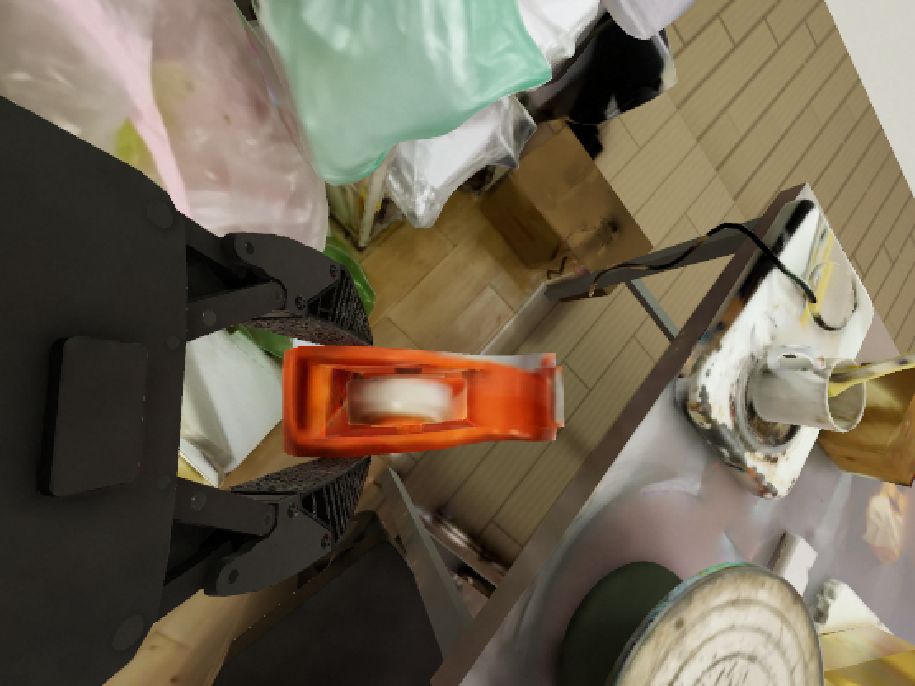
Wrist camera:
1. Where does the white heater stand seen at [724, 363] lie vertically with respect to the gripper's line of approach, according to the wrist camera? Measure in mm. Answer in JSON. Use signs: + is down.
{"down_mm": -37}
2. Estimate the distance from the fingertips to the pale green bag seen at [386, 28]. Measure in mm. Answer in JSON.
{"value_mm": 245}
3. Would you say the white heater stand is left or right of the gripper? Answer in JSON.
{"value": "right"}
4. Would the white heater stand remain out ahead of the end effector after it moves 200 millimeters forward? Answer in JSON.
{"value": true}
